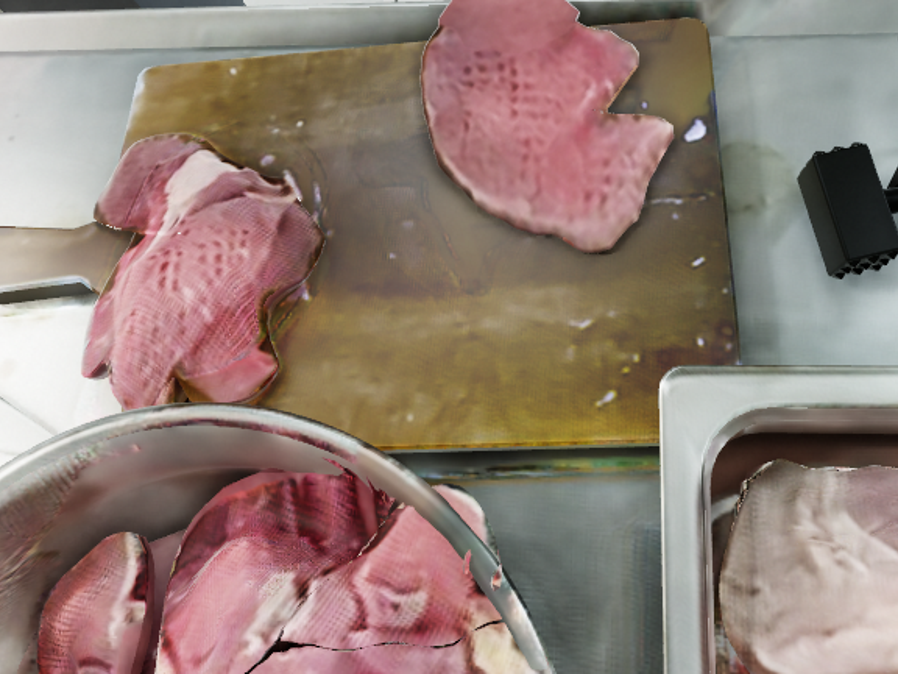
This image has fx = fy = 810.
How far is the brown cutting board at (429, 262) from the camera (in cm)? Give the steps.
Actual size: about 24.2 cm
Endpoints: (410, 42), (447, 452)
Size in pixels = sqrt((447 - 410)^2 + (452 - 42)^2) = 412 px
Depth = focal length * actual size / size in pixels = 810 * 24.2 / 412 = 47.6 cm
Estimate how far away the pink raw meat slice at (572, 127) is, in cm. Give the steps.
Actual size: about 14.9 cm
Endpoints: (420, 62), (657, 164)
Size in pixels = sqrt((657 - 420)^2 + (164 - 62)^2) = 258 px
Depth = focal length * actual size / size in pixels = 810 * 14.9 / 258 = 46.8 cm
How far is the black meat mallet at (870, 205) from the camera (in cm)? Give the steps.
Actual size: about 6.4 cm
Endpoints: (851, 144), (888, 261)
Size in pixels = sqrt((888 - 851)^2 + (261 - 144)^2) = 123 px
Depth = focal length * actual size / size in pixels = 810 * 6.4 / 123 = 42.1 cm
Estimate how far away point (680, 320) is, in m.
0.427
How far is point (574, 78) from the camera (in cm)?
45.5
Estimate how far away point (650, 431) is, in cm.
41.6
